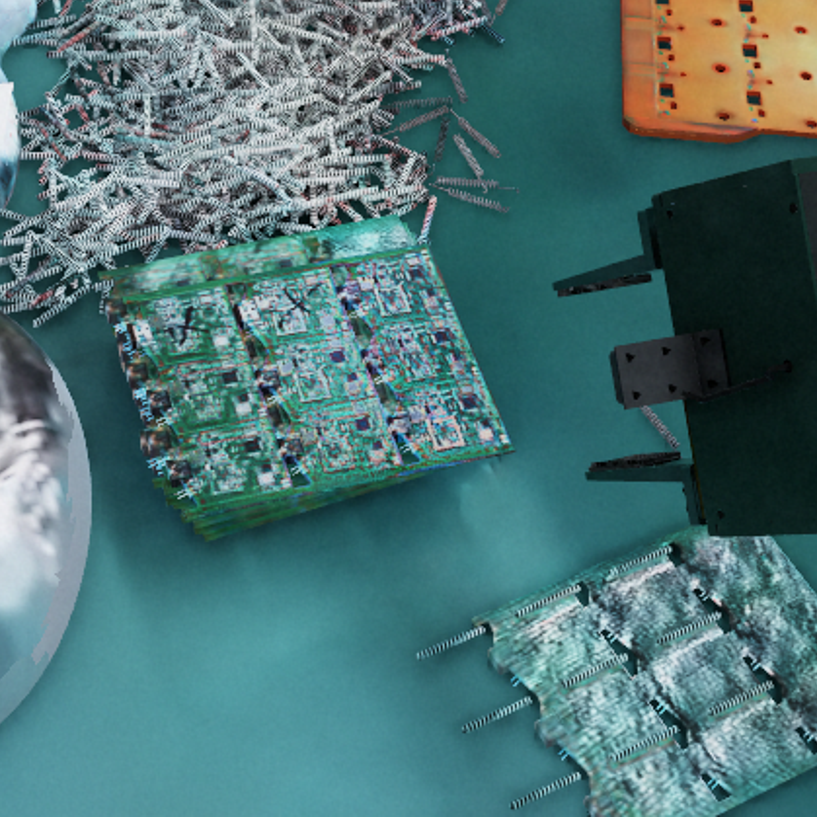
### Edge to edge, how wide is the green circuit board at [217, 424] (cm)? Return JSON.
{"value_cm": 18.2}

